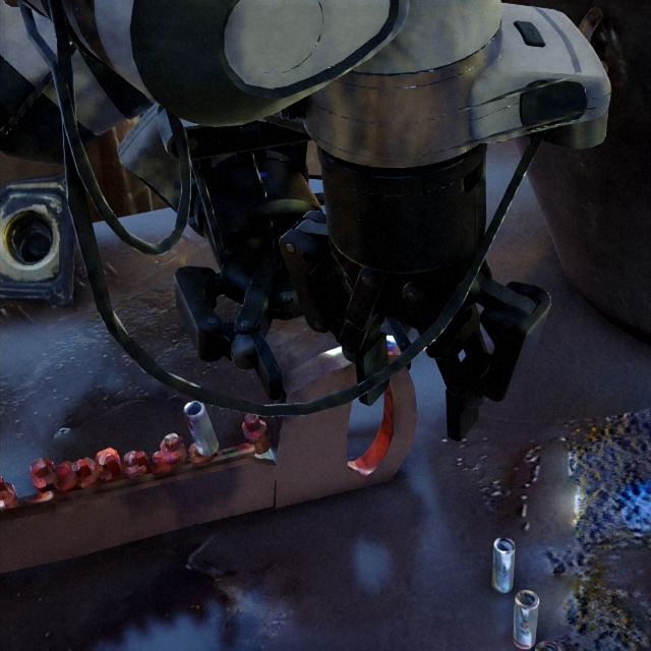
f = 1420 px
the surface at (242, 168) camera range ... 0.891 m
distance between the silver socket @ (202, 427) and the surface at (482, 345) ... 0.171 m
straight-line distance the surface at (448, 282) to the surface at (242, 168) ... 0.267 m
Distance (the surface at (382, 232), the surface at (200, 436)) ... 0.210 m
